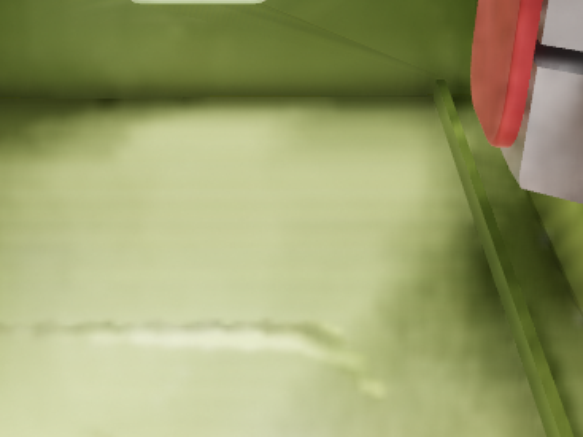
1. From the camera's point of view, is the spot at [561, 88] or the spot at [143, 59] farther away?
the spot at [143, 59]
2. Can you measure the spot at [143, 59] to the spot at [377, 42] in cm?
approximately 5.2 centimeters
3. How far back from the lens is the spot at [505, 428] in cm?
approximately 14.5 centimeters
4. Depth reading at the spot at [150, 356] in cm?
approximately 15.2 centimeters
